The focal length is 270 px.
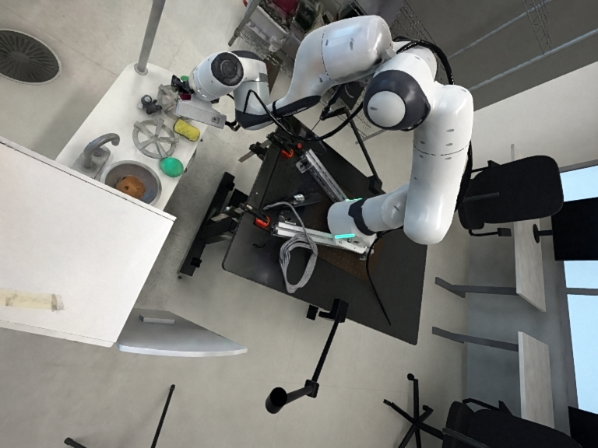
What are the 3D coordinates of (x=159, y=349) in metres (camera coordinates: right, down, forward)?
(-0.248, 0.223, 0.479)

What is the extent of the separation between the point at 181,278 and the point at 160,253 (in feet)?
0.516

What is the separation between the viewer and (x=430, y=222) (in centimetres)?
63.4

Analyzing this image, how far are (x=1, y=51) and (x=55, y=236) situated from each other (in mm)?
1176

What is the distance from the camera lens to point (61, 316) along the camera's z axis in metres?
0.435

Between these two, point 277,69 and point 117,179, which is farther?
point 277,69

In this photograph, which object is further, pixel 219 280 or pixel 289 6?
pixel 289 6

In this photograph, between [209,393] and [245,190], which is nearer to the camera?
[209,393]

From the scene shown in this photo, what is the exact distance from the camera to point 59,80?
113.9cm

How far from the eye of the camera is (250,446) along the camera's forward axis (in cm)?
142.8

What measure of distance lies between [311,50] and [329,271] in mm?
686

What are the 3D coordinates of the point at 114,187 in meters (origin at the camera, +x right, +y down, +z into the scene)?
(-0.586, -0.117, 0.856)

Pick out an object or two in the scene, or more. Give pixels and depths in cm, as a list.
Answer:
- tap spout (88, 154): 69.2 cm
- toy fridge door (142, 326): 70.0 cm
- yellow plushie (191, 130): 94.8 cm
- green plushie (173, 169): 89.1 cm

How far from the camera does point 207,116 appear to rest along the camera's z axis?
0.765m

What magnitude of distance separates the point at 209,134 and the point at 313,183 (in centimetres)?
84.9

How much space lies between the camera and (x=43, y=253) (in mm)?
433

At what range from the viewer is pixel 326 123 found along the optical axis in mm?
2127

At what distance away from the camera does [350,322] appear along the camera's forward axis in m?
1.997
